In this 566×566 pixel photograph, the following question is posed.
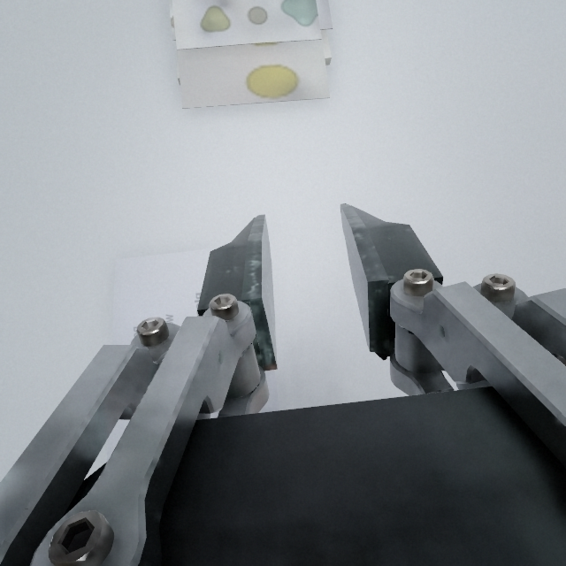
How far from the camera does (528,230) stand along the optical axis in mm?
211

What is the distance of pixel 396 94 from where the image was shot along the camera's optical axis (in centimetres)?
21.7

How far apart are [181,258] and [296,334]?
6.4cm

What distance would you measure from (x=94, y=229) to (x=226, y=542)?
0.183m

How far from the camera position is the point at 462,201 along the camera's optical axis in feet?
0.691

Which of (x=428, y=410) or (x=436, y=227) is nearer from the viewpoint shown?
(x=428, y=410)

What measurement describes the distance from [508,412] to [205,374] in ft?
0.133

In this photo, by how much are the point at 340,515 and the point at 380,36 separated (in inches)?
9.41

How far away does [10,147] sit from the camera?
0.661 ft

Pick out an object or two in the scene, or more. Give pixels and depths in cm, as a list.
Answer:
- sticker sheet (325, 5): 20.9 cm

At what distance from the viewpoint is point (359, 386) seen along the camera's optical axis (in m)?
0.195

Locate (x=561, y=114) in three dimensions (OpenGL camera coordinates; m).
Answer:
(0.147, 0.089, -0.221)

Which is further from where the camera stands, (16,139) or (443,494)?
(16,139)

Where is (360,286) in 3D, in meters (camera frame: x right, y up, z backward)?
(0.018, -0.001, -0.100)

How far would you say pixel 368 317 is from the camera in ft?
0.294

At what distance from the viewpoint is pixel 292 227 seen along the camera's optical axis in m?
0.204

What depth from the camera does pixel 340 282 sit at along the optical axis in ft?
0.661
